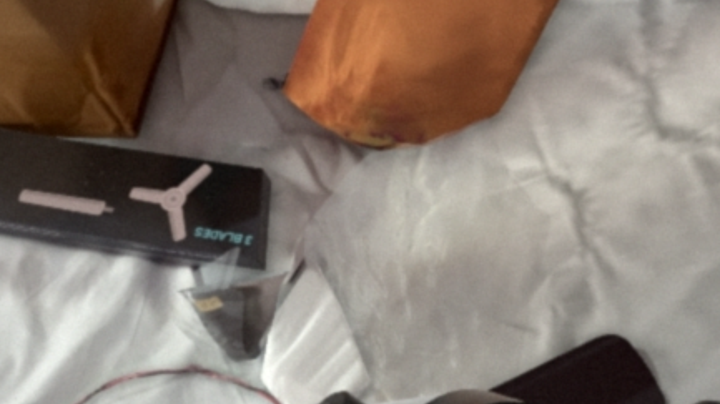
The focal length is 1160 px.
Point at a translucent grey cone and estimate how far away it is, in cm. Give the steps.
Position in the image: (221, 301)
Opposite edges: (214, 375), (236, 248)
Size in the image = sqrt((236 - 214)**2 + (375 - 248)**2) = 129 px
Actual size ~ 14.7 cm
Distance = focal length * actual size / size in the image = 1160 * 14.7 / 129 = 132.2 cm
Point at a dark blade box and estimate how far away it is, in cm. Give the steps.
Position in the image: (80, 198)
Opposite edges: (94, 244), (109, 146)
Size in the image = sqrt((109 - 94)**2 + (244 - 146)**2) = 99 px
Actual size ~ 12.7 cm
Distance = focal length * actual size / size in the image = 1160 * 12.7 / 99 = 148.8 cm
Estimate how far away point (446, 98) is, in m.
1.380
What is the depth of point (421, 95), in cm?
136.0
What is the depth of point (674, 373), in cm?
123.7
